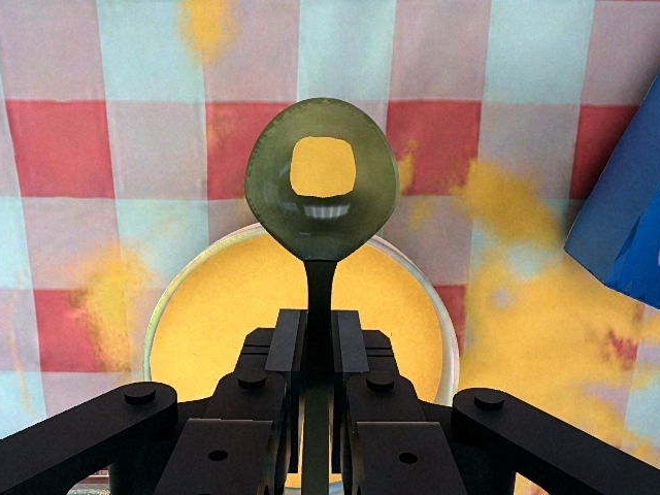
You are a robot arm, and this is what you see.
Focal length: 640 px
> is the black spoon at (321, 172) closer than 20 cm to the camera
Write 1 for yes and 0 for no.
1
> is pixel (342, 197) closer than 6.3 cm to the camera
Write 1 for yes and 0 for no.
0
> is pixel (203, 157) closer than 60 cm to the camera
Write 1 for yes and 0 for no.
1
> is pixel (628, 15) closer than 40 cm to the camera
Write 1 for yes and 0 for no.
1
